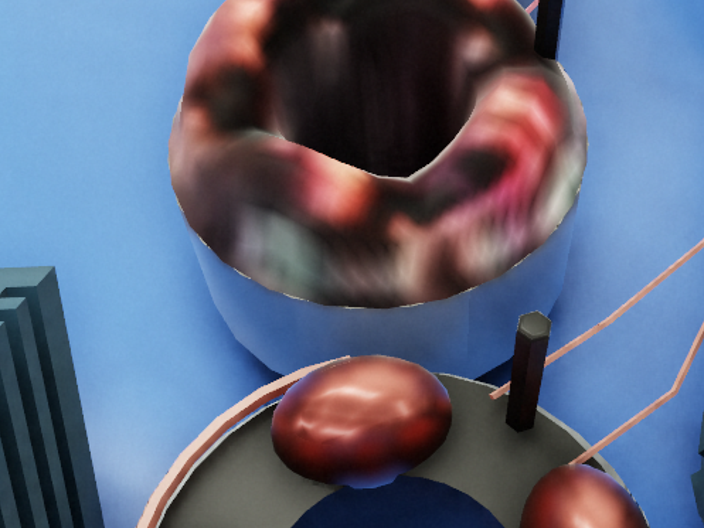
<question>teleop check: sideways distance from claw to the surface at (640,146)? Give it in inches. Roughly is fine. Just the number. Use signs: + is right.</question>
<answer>+1</answer>
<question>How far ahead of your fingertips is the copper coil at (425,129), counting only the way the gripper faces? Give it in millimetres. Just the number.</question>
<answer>26</answer>
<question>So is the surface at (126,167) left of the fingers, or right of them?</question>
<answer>left</answer>
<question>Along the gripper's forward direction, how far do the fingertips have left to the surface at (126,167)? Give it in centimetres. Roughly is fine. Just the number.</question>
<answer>4</answer>
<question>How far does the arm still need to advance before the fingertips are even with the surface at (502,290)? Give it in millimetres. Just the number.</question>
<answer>7</answer>
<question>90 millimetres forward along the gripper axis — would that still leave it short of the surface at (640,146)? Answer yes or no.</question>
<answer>No.</answer>
